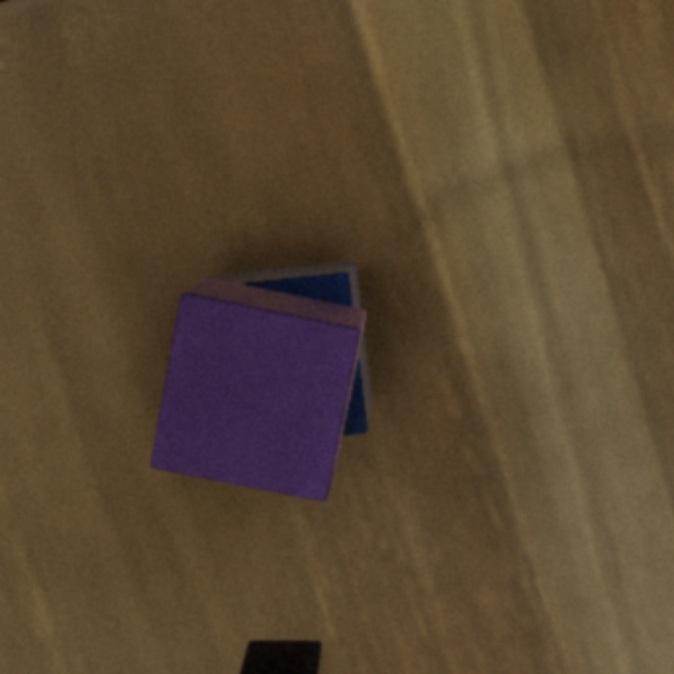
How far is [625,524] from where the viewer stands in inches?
11.13

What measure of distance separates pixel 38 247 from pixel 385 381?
6.3 centimetres

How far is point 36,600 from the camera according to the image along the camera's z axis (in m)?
0.290

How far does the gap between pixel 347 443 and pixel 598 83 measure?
0.245ft

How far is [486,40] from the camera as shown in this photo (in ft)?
0.900

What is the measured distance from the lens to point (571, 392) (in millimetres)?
281

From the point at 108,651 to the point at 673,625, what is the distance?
100mm

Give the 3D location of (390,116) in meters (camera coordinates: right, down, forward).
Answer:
(0.009, -0.037, 0.277)

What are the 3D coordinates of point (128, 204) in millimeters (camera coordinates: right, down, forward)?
(-35, -22, 281)

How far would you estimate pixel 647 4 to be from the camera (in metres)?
0.272

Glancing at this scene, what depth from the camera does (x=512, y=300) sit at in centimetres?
27.9

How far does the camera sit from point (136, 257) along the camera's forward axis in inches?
11.10

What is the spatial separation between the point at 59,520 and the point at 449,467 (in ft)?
0.225

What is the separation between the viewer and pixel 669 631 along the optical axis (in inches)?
11.20

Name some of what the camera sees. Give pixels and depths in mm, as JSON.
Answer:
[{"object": "purple cube", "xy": [230, 410], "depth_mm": 231}]
